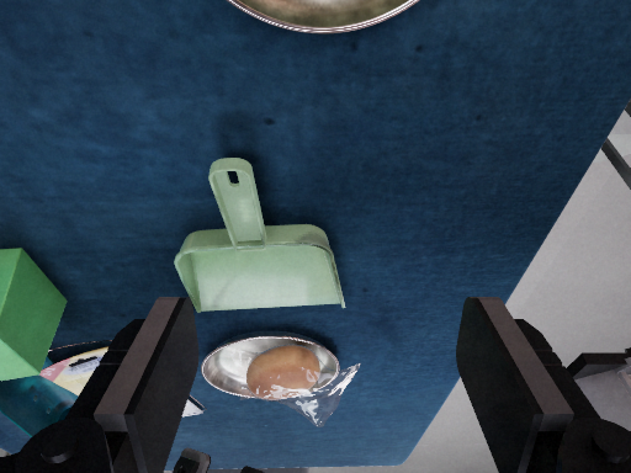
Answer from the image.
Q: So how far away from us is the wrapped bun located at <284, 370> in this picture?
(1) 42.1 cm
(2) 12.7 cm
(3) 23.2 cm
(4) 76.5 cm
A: 1
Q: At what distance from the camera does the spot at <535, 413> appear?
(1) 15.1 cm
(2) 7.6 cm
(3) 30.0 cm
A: 2
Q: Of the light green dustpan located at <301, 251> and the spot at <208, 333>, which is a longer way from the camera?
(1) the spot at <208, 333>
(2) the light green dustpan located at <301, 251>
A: 1
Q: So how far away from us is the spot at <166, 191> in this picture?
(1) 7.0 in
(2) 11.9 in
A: 2
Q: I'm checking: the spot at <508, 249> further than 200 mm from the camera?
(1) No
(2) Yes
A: 2
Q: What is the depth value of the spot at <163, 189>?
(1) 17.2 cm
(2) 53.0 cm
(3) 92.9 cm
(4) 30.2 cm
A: 4
